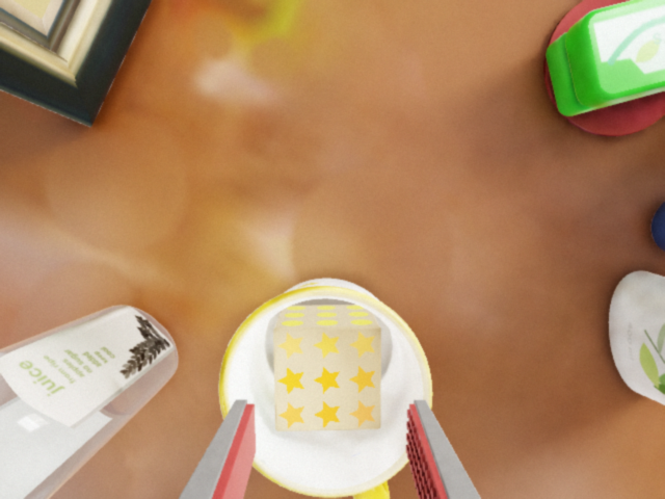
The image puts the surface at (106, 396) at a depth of 7.9 inches.
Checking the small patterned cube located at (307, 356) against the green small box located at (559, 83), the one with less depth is the small patterned cube.
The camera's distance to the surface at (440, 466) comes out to 5.3 inches.
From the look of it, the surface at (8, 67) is 8.6 inches from the camera.
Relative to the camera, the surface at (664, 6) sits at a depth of 9.5 inches.
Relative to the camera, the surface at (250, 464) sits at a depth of 6.5 inches.
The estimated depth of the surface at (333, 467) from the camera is 8.8 inches.
